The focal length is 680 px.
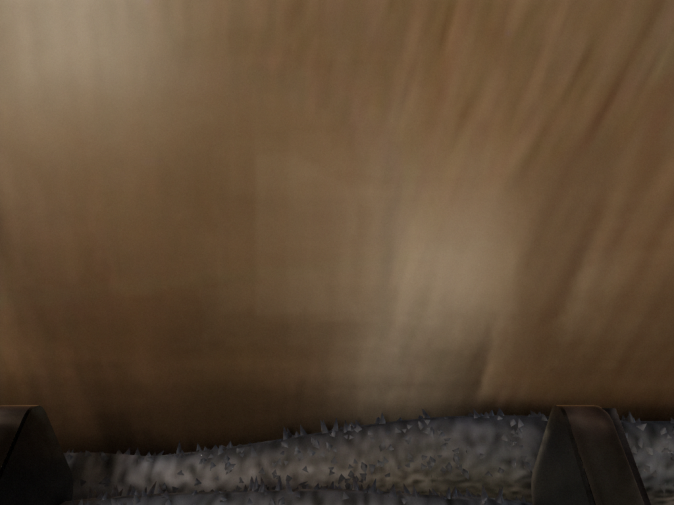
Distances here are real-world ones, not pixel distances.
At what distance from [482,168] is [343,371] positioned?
0.135 ft

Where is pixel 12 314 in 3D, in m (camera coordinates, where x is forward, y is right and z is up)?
(0.098, -0.047, -0.009)

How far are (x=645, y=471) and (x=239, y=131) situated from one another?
0.082 metres

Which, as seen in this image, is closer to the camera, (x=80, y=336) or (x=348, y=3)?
(x=348, y=3)

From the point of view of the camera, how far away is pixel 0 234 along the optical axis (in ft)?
0.290

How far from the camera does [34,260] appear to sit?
0.091 metres

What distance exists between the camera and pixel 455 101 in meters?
0.075

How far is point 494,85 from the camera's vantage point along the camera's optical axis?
7.4 cm

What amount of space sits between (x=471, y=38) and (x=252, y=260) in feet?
0.131

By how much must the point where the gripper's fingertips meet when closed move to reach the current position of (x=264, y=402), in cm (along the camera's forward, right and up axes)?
(1.1, -0.7, -0.2)

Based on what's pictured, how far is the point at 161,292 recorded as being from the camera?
0.095 metres

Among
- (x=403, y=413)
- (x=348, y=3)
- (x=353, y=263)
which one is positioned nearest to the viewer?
(x=348, y=3)

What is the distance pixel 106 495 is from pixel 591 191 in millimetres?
78

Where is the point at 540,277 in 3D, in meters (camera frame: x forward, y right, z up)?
(0.092, 0.028, -0.003)

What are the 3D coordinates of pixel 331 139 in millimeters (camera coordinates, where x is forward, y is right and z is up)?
(79, -1, 13)

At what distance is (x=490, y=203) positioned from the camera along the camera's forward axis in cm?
8.4

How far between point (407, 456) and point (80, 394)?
0.176ft

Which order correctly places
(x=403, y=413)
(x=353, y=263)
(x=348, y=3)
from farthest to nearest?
(x=403, y=413)
(x=353, y=263)
(x=348, y=3)

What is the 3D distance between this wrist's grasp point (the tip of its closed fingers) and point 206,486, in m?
0.022

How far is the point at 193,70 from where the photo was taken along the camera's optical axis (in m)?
0.073

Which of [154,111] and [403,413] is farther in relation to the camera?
[403,413]

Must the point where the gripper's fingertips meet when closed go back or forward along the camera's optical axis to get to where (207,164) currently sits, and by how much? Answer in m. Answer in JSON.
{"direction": "back", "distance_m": 0.019}

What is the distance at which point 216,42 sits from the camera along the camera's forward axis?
7.1 centimetres

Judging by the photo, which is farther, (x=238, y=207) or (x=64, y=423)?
(x=64, y=423)

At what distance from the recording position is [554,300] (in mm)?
95

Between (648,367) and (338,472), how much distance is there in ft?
0.167

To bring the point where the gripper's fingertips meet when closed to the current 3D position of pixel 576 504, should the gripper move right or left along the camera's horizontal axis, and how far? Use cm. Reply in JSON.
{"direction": "right", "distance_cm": 3.3}
